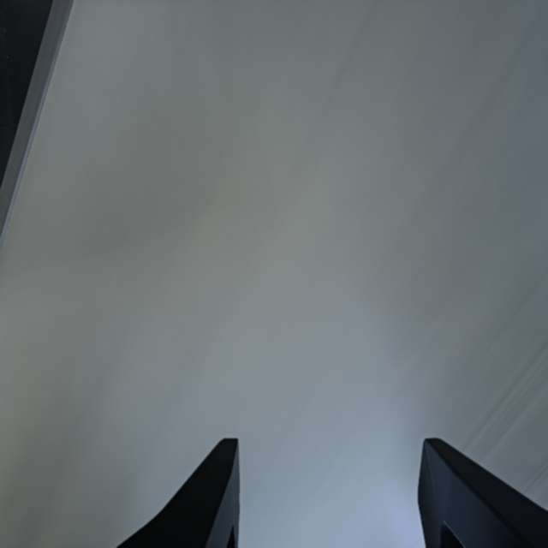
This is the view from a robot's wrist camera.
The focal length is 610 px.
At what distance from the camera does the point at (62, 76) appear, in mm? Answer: Close to 131 millimetres.
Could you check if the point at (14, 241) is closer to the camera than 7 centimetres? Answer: no
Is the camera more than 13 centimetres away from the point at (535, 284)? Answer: yes
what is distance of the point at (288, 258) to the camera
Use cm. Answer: Close to 18.2 centimetres.
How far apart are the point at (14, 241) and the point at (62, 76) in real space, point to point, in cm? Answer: They're about 4.2 centimetres apart.
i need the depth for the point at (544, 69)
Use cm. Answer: Close to 17.7 centimetres.
